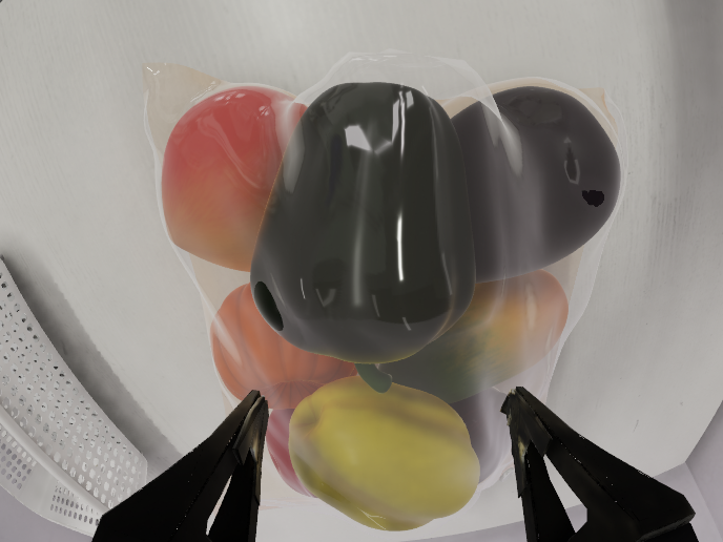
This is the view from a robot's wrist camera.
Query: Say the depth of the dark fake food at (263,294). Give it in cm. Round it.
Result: 10
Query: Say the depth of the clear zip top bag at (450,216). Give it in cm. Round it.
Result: 7
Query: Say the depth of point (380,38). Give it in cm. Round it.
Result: 15
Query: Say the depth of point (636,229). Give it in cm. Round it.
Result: 19
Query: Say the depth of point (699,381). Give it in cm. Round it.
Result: 27
